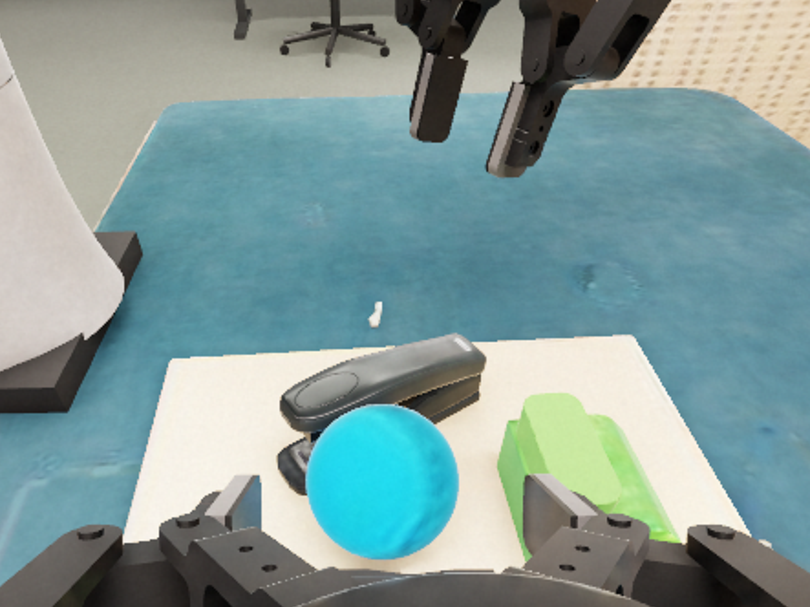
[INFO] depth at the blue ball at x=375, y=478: 22 centimetres
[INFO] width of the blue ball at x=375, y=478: 6 centimetres
